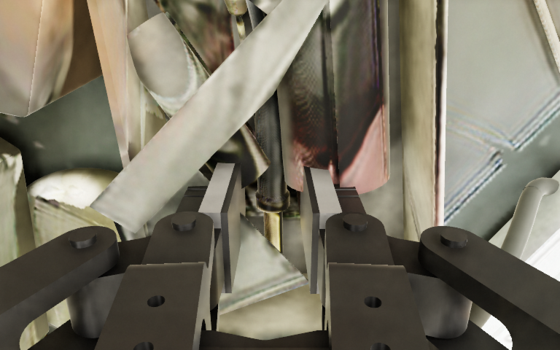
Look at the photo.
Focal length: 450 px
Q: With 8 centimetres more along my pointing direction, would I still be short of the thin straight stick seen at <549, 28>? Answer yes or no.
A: no
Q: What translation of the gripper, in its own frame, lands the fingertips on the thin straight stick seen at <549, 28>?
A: right: 9.2 centimetres, up: 4.3 centimetres, forward: 3.9 centimetres
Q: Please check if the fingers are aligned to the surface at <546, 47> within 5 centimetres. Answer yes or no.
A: no
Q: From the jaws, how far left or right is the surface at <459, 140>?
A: right: 6.9 centimetres
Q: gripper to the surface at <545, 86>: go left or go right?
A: right
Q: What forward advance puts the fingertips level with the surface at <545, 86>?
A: 4.2 centimetres
